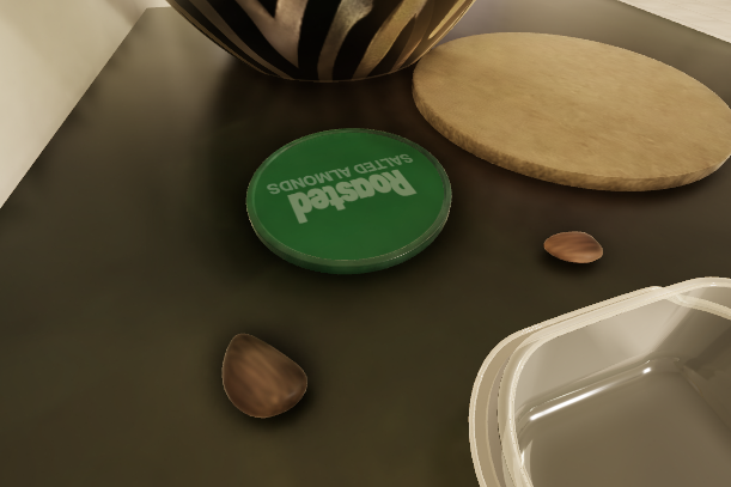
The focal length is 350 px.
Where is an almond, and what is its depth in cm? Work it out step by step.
Position in the image: (245, 376)
Opposite edges: (225, 357), (295, 404)
Size in pixels = √((295 − 225)² + (404 − 357)²) = 84 px
Physical size ≈ 2.4 cm
Distance from the camera = focal length × physical size / size in pixels = 350 × 2.4 / 84 = 10.0 cm
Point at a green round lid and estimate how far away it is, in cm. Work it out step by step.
Position in the image: (323, 214)
Opposite edges: (246, 201), (450, 201)
Size in pixels = 450 − 246 = 204 px
Physical size ≈ 8.5 cm
Distance from the camera = focal length × physical size / size in pixels = 350 × 8.5 / 204 = 14.6 cm
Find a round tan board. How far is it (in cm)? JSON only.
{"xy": [544, 135], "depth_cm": 17.6}
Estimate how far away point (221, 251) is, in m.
0.133
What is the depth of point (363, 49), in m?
0.198
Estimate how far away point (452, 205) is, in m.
0.153
